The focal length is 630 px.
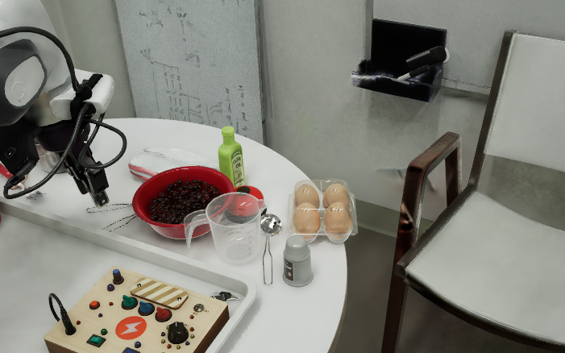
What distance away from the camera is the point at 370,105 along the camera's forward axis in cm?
188.1

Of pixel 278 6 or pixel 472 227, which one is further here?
pixel 278 6

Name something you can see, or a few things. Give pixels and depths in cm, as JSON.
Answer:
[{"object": "chair", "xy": [513, 284], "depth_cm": 136.4}, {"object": "red bowl", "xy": [225, 184], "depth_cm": 104.5}, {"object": "clear measuring cup", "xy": [229, 222], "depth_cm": 98.6}, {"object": "grey shaker", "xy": [300, 250], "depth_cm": 88.1}]

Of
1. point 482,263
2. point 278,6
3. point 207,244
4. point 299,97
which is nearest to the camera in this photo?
point 207,244

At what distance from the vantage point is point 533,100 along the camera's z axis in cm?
152.5

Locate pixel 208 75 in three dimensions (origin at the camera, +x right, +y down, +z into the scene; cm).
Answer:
(-24.8, -33.9, 211.2)

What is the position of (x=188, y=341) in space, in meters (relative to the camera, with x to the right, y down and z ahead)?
(-0.118, 0.207, 0.791)

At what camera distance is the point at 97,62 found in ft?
7.88

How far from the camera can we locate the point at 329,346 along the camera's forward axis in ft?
2.69

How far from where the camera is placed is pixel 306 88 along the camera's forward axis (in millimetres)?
1967

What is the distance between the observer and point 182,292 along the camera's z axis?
85.9cm

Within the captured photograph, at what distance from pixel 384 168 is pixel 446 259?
0.62 meters

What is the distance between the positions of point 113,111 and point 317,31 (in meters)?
1.04

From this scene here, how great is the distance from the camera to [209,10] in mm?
1972

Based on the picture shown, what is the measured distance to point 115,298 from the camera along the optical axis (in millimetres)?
863

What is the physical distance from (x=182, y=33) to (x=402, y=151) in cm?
81.4

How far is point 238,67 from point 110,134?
2.653ft

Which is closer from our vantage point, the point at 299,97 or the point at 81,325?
the point at 81,325
